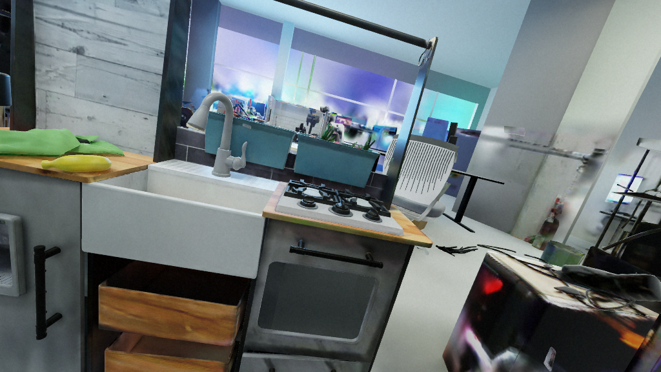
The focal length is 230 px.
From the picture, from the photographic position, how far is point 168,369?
568 mm

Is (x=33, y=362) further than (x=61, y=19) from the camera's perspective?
No

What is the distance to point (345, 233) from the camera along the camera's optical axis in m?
0.52

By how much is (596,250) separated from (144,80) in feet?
6.27

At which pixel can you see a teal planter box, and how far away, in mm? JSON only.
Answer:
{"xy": [358, 163], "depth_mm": 708}

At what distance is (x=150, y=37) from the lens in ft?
1.94

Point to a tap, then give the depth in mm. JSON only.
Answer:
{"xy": [201, 125], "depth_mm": 525}

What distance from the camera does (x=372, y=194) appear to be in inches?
30.64

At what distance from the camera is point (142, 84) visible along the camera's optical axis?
61.8 centimetres

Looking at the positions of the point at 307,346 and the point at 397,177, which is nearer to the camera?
the point at 307,346

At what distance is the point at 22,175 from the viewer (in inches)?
16.58

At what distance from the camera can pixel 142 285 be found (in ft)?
2.09

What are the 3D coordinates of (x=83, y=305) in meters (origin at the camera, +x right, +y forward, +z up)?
(-0.541, 0.497, -0.261)

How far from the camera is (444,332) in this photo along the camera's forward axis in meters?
1.06

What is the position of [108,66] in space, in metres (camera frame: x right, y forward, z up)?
(-0.588, 0.602, 0.318)

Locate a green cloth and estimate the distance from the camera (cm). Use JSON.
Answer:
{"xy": [27, 140], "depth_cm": 45.7}

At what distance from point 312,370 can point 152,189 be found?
24.80 inches

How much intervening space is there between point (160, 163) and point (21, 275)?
33.4cm

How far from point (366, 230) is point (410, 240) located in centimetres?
10.4

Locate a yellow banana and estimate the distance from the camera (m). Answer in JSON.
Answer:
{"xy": [78, 165], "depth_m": 0.427}
